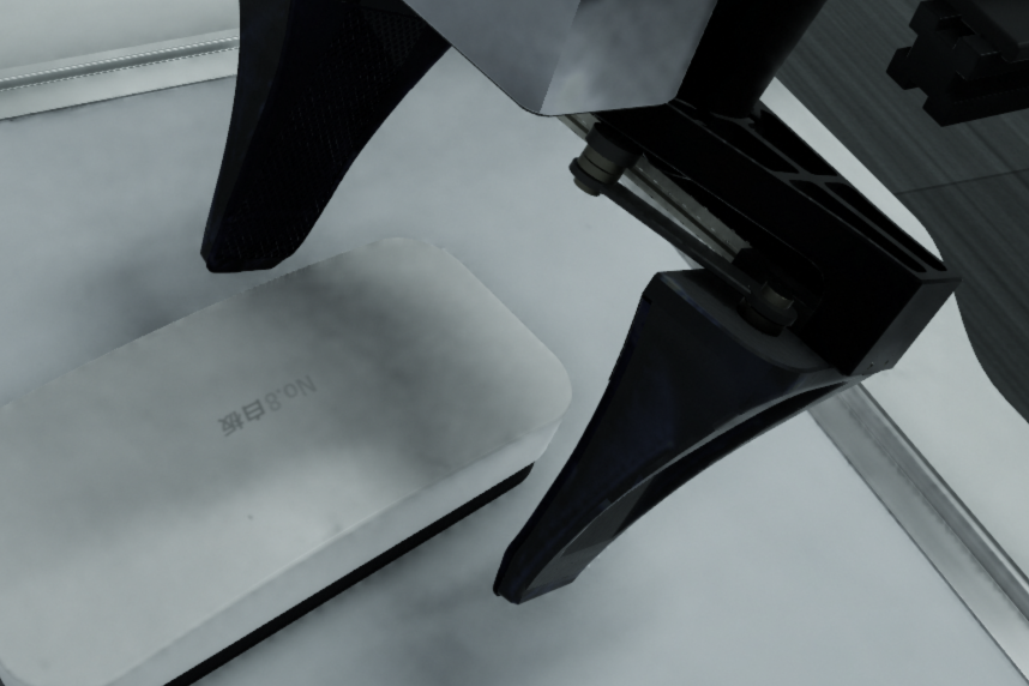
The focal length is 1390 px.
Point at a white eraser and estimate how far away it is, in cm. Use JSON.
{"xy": [113, 549], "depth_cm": 24.5}
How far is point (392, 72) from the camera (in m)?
0.292
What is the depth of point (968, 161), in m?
1.668
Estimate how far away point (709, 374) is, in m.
0.208
